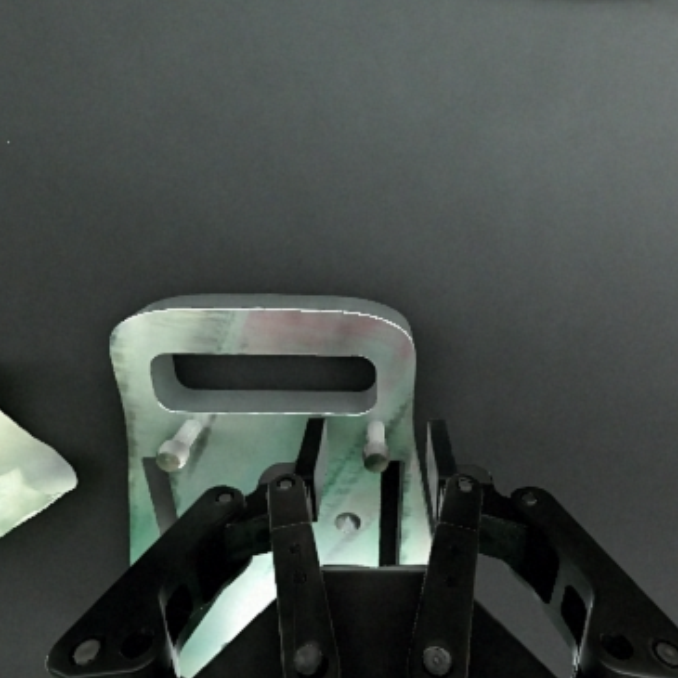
Between the point at (508,344) and the point at (162,6), the closer to the fingers is the point at (508,344).
